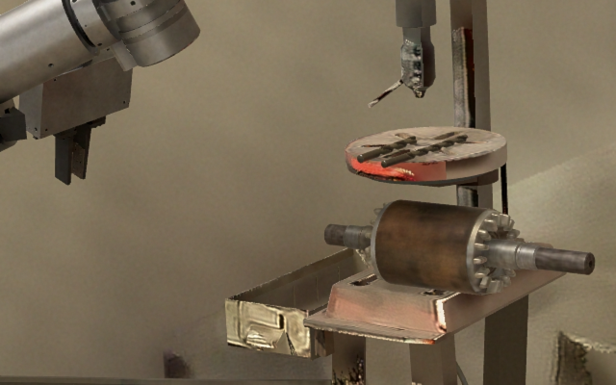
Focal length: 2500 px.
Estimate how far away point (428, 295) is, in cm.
310.1
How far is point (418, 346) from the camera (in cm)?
311.1
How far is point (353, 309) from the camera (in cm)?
313.1
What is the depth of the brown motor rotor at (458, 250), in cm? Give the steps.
Real size: about 10.6 cm
Edge pixels: (454, 291), (464, 206)
Size in the image = sqrt((464 - 454)^2 + (291 - 206)^2) = 86 px
Distance = focal length * real size / size in the image = 2500 * 10.6 / 86 = 308.1 cm
